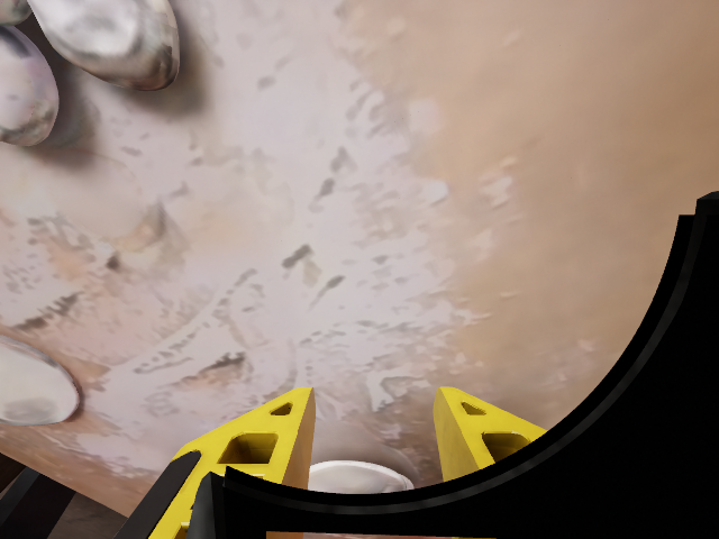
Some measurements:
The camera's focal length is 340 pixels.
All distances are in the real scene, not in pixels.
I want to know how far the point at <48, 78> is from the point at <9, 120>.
1.5 cm
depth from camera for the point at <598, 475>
1.4 cm
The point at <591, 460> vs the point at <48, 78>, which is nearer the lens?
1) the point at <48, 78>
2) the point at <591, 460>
2) the point at <591, 460>
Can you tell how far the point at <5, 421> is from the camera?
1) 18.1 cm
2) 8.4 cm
1) 18.1 cm
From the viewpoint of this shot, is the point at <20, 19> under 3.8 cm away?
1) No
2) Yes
1) No
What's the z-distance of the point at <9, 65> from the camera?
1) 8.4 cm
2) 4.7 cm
1) 8.4 cm
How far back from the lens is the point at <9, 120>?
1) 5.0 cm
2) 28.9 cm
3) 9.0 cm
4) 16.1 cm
3) 9.0 cm
